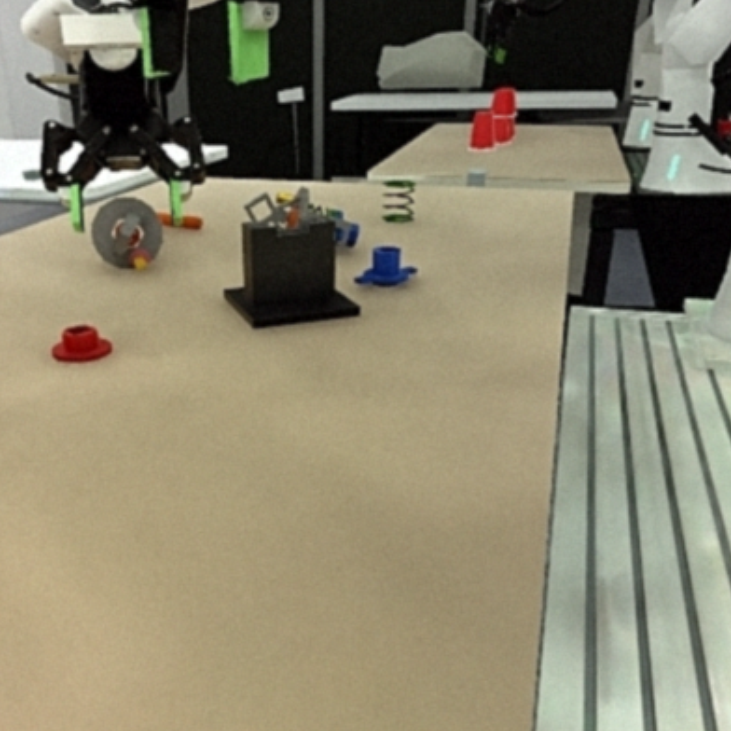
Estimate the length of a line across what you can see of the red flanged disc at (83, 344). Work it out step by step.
Physical size ≈ 3.7 cm
Opposite edges: (57, 344), (111, 344)
Size in the image = 111 - 57 = 54 px
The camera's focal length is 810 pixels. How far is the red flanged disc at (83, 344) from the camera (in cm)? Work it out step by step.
Depth = focal length × physical size / size in the image = 810 × 3.7 / 54 = 55.5 cm
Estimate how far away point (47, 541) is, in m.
0.342
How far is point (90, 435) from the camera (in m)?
0.433
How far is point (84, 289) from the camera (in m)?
0.689
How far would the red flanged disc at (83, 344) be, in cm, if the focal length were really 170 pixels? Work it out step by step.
Depth = focal length × physical size / size in the image = 170 × 3.7 / 54 = 11.6 cm
